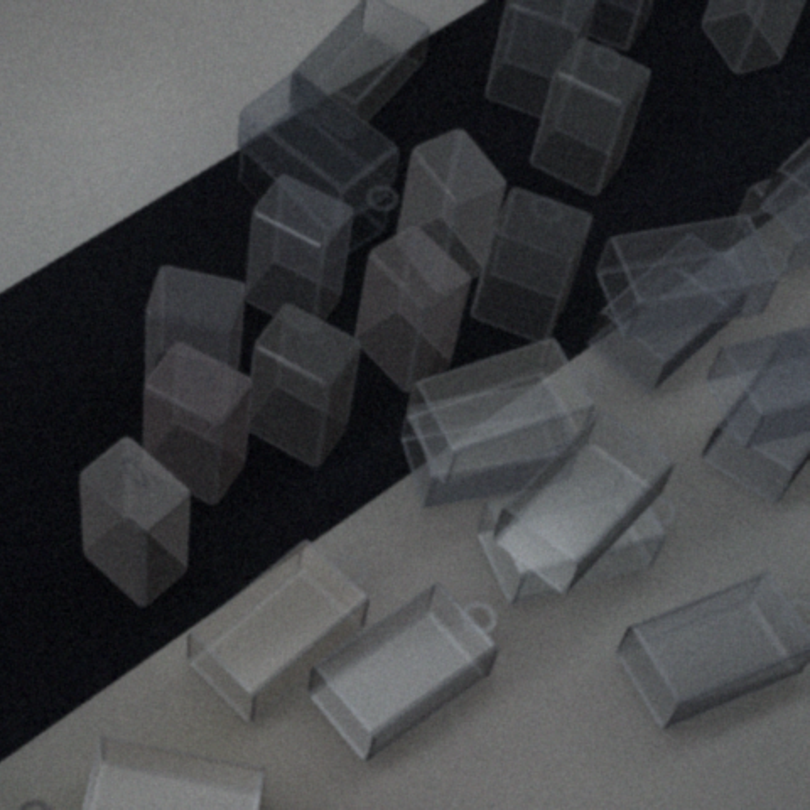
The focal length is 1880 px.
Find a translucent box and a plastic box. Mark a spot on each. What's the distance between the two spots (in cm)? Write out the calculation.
Translucent box: pixel (402, 292), depth: about 88.9 cm
Plastic box: pixel (731, 275), depth: about 90.5 cm
Difference across the image: about 16.1 cm
Depth difference = 90.5 - 88.9 = 1.6 cm
Distance = sqrt(difference across the image^2 + depth difference^2) = sqrt(16.1^2 + 1.6^2) = 16.2 cm
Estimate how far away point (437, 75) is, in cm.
105.6
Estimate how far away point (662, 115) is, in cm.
104.1
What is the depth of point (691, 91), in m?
1.051
